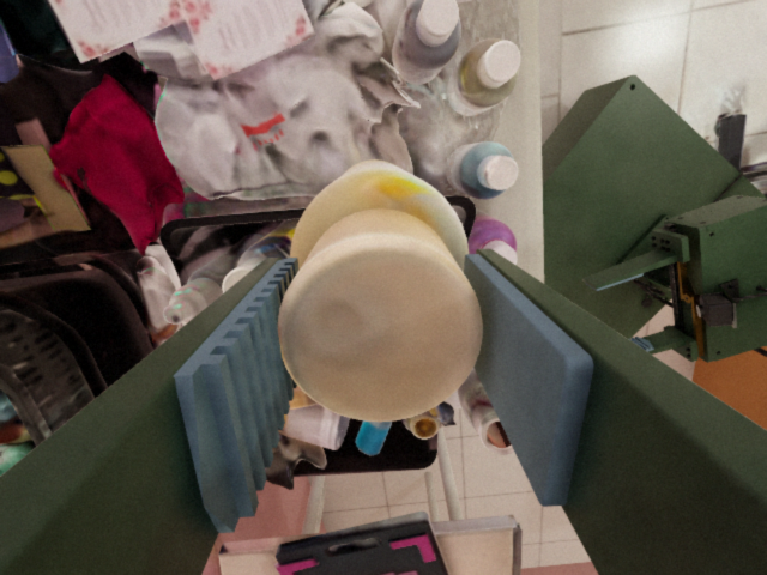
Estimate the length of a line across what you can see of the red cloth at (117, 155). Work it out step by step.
True size ≈ 13.5 cm
Endpoints: (71, 110), (167, 205)
Size in pixels = √((167 − 71)² + (205 − 110)²) = 135 px
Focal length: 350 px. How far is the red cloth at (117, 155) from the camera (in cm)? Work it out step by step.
Depth = focal length × true size ÷ size in pixels = 350 × 13.5 ÷ 135 = 35.0 cm
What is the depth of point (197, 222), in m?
0.311
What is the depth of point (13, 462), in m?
0.278
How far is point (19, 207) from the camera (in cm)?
38.2
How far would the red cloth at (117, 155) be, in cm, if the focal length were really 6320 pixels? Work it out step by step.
Depth = focal length × true size ÷ size in pixels = 6320 × 13.5 ÷ 135 = 632.0 cm
